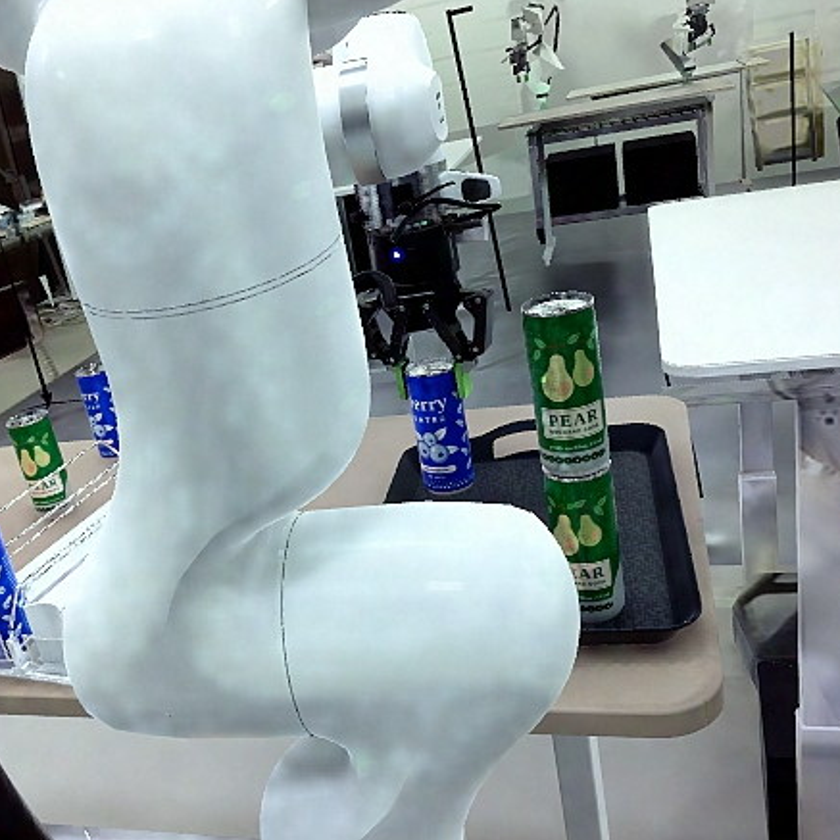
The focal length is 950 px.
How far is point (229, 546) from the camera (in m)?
0.41
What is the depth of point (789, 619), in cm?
196.9
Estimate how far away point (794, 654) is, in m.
1.87
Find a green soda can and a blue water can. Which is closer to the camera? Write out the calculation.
Green soda can: pixel (577, 402), depth ≈ 70.1 cm
Blue water can: pixel (452, 441), depth ≈ 94.5 cm
Comparison: 70.1 < 94.5
Answer: green soda can
